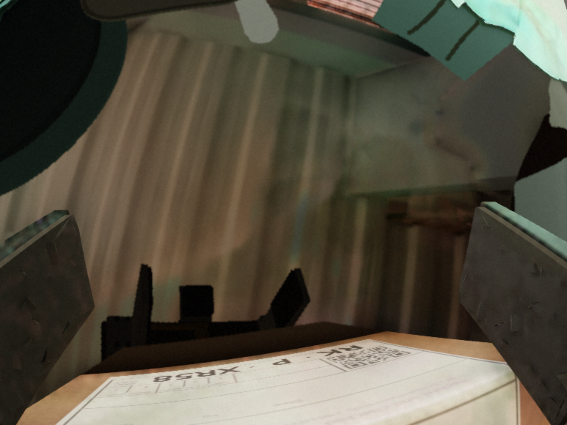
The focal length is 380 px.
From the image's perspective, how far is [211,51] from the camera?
0.548 ft

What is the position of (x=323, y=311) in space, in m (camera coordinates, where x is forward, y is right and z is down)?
(0.151, 0.017, 0.041)

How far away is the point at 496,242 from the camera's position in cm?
6.6

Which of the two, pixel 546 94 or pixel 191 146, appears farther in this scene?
pixel 546 94

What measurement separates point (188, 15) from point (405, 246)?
155 millimetres

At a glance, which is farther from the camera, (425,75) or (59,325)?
(425,75)

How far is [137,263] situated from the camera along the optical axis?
0.457ft

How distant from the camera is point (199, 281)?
0.143 m

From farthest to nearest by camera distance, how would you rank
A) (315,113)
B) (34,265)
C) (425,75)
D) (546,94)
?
(546,94) > (425,75) > (315,113) > (34,265)

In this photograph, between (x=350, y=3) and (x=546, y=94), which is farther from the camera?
(x=546, y=94)

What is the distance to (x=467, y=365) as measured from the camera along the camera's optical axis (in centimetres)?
7.6

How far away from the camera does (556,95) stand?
0.735ft

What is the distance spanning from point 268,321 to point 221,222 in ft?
0.143

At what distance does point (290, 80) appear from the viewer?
17.2 centimetres

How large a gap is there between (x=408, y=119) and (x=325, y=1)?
8.3 centimetres

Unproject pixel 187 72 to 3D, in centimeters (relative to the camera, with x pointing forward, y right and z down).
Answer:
(16.2, -4.4, -6.5)

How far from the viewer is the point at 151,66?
0.159 meters

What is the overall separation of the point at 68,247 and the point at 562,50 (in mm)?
355

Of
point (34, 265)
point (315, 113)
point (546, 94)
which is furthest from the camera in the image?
point (546, 94)

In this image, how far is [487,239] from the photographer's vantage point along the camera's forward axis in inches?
2.74

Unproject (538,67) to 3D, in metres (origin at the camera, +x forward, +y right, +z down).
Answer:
(0.226, 0.192, -0.112)

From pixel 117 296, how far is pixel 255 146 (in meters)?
0.085

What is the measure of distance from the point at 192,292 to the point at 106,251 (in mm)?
38
